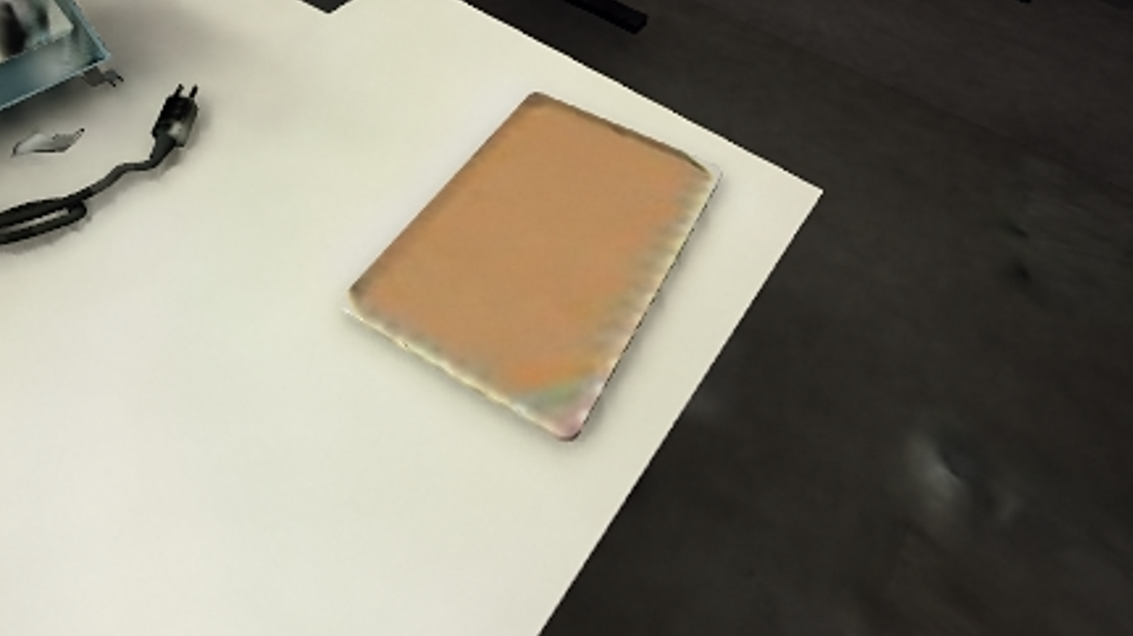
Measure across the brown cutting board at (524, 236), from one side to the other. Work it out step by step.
Physical span ~ 19.0 cm
Edges: (442, 188), (649, 310)
Span in pixels = sqrt((649 - 442)**2 + (310 - 188)**2) = 240 px
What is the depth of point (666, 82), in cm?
174.5
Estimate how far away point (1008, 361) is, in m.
1.280
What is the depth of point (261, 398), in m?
0.380
